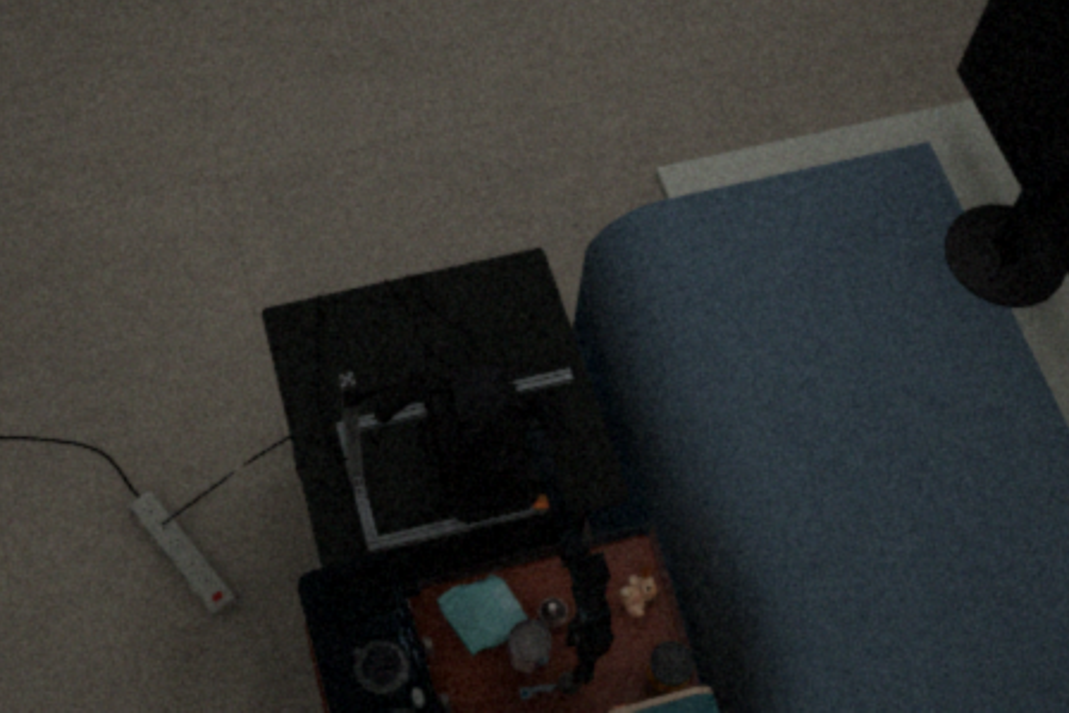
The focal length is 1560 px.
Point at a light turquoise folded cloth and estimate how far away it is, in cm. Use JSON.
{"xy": [483, 621], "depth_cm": 238.8}
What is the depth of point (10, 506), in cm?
322.6
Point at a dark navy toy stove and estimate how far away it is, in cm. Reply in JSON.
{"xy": [375, 668], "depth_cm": 231.2}
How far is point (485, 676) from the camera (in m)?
2.35
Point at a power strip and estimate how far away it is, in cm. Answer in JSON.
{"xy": [182, 552], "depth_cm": 313.8}
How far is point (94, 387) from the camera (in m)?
3.37
